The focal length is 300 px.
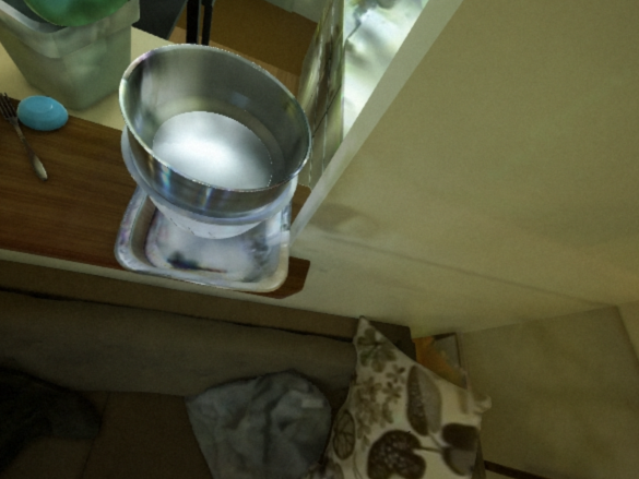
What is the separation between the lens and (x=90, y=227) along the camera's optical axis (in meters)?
0.476

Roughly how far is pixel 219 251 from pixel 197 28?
172.8 centimetres

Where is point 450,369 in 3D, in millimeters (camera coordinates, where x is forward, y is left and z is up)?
(1039, -440, -440)

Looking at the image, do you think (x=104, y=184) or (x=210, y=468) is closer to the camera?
(x=104, y=184)

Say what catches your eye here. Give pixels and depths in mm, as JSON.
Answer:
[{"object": "gray blanket", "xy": [263, 433], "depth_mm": 911}, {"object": "metal utensil", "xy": [38, 168], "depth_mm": 477}, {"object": "floral pillow", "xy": [368, 456], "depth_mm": 819}, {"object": "metal bowl", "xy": [193, 106], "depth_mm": 482}]

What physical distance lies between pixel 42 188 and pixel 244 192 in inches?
14.83

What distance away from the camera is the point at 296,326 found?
0.933 metres

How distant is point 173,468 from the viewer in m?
0.875

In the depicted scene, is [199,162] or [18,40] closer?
[199,162]

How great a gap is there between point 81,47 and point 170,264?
48.5 cm

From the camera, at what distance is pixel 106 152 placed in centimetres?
53.5

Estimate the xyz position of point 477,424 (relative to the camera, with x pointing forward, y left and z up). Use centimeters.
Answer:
(77.5, -39.5, -46.6)

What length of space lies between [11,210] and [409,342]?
3.477ft

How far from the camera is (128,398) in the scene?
90.7 cm

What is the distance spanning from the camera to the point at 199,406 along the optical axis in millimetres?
940

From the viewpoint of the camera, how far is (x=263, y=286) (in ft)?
1.588

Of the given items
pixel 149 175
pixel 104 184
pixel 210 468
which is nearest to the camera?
pixel 149 175

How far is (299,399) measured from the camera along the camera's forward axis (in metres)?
0.910
